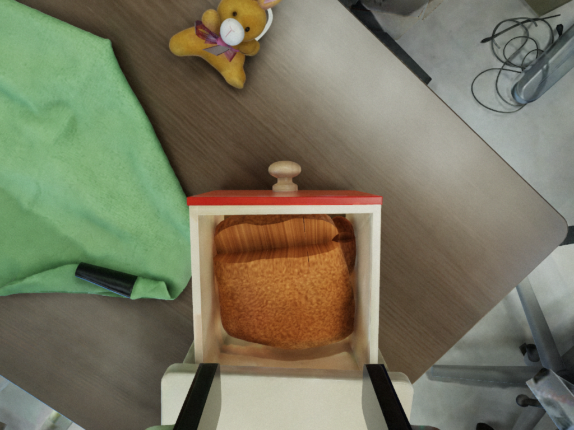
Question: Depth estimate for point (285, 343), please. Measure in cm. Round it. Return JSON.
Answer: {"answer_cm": 24}

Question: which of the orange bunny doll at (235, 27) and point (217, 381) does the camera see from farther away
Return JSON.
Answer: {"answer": "orange bunny doll at (235, 27)"}

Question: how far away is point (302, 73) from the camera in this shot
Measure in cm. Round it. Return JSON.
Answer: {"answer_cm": 26}

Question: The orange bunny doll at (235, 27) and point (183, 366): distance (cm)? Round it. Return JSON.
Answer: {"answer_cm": 21}

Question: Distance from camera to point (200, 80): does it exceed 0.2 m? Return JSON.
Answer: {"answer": true}

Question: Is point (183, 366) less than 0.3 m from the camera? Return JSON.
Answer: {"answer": true}

